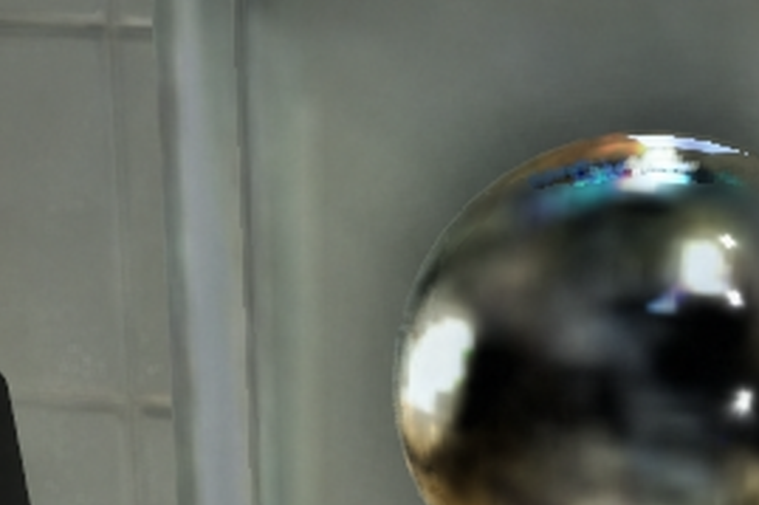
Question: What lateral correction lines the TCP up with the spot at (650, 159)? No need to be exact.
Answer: 1 cm to the right

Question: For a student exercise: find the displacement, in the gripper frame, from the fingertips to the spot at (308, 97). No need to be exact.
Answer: 1 cm to the left / 1 cm up / 4 cm forward

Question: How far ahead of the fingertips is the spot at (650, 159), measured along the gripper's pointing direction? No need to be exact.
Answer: 1 cm

